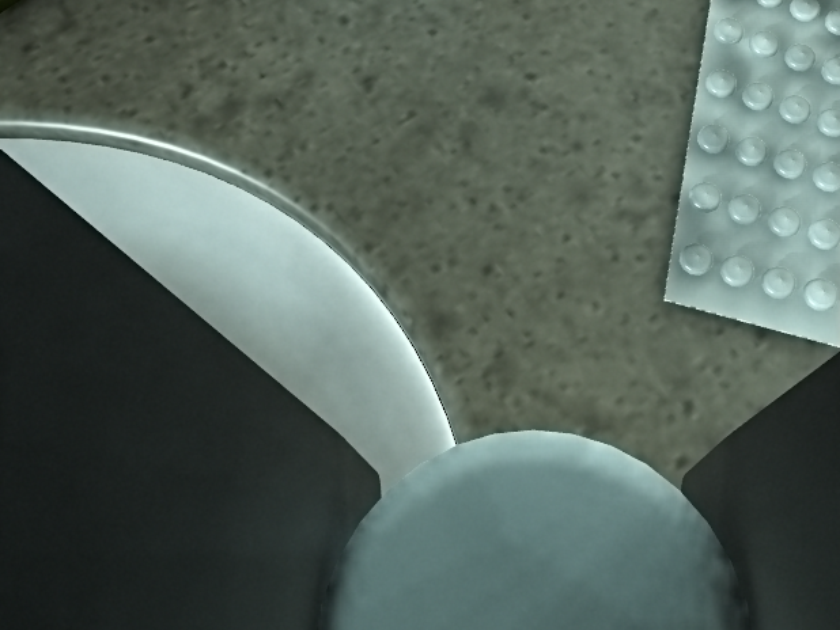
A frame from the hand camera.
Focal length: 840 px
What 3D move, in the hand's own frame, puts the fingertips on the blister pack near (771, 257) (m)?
right: 0.073 metres, down: 0.029 metres, forward: 0.165 metres
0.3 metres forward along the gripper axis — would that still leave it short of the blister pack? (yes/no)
no
